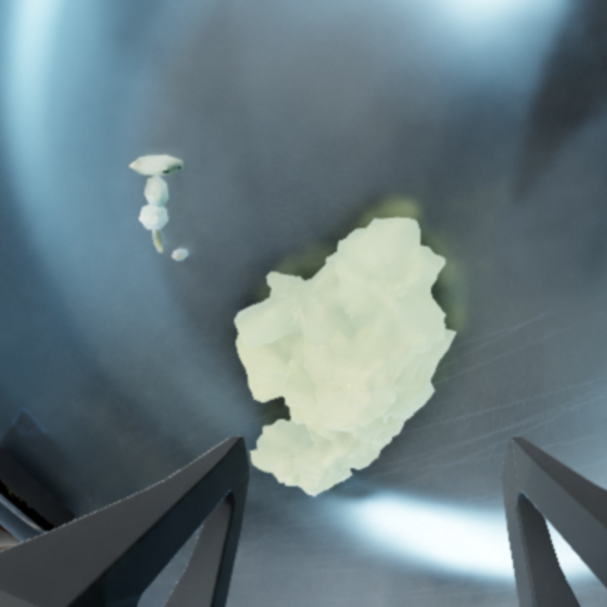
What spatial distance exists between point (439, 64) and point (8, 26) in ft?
0.355

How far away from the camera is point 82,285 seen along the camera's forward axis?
0.139 meters

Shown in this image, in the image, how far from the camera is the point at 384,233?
5.04 inches

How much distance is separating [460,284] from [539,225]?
1.27 inches

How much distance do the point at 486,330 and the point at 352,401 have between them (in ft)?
0.173

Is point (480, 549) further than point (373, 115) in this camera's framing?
Yes

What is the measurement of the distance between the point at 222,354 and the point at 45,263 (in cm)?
6.9

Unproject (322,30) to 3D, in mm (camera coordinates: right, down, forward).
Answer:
(3, -67, 99)

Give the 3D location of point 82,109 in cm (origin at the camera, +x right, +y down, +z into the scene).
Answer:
(-6.1, -5.1, 10.7)

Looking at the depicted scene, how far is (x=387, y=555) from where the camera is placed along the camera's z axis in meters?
0.174

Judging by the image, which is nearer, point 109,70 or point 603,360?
point 109,70

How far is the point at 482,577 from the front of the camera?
0.162 meters

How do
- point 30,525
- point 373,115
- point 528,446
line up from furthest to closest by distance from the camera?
point 30,525, point 373,115, point 528,446

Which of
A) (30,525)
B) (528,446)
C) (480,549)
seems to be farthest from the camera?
(480,549)

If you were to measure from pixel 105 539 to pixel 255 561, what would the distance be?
13.6 cm

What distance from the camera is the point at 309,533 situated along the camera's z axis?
6.99 inches

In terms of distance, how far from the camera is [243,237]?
0.142 meters

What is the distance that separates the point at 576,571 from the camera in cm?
14.4

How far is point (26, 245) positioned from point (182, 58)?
0.236 ft

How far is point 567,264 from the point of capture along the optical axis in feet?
0.410

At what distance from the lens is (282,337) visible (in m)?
0.149

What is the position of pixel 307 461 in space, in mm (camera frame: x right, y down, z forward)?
(1, 55, 154)

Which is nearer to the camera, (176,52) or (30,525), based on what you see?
(176,52)
